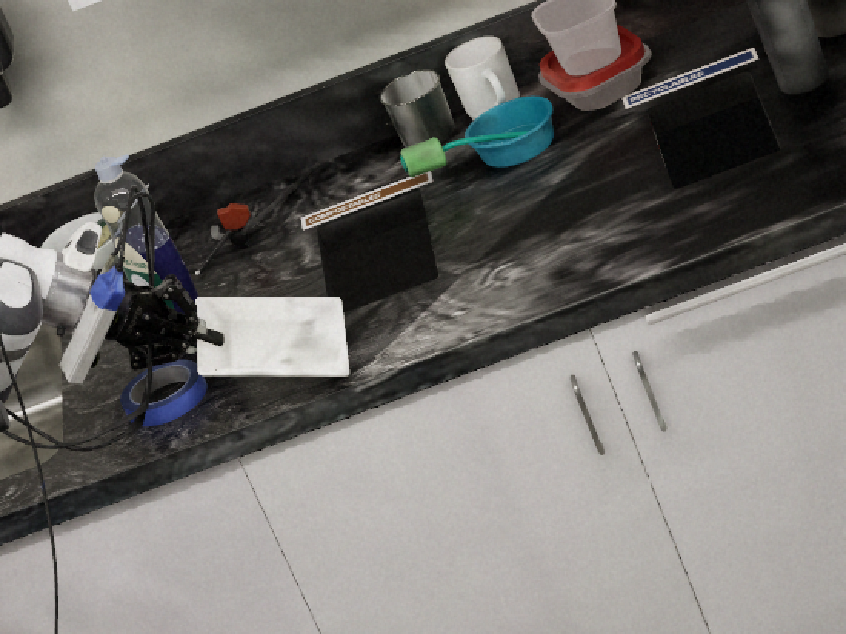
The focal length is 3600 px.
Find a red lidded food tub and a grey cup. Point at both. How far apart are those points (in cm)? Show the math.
Red lidded food tub: pixel (620, 76), depth ~ 460.9 cm
Grey cup: pixel (405, 99), depth ~ 477.2 cm
Difference across the image ~ 27.4 cm
Depth difference = 477.2 - 460.9 = 16.3 cm
Straight-line distance = sqrt(difference across the image**2 + depth difference**2) = sqrt(27.4**2 + 16.3**2) = 31.9 cm
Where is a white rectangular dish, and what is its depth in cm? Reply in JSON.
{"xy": [308, 336], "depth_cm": 438.3}
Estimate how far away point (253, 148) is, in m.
4.80
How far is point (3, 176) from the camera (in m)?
4.80
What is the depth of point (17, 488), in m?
4.40
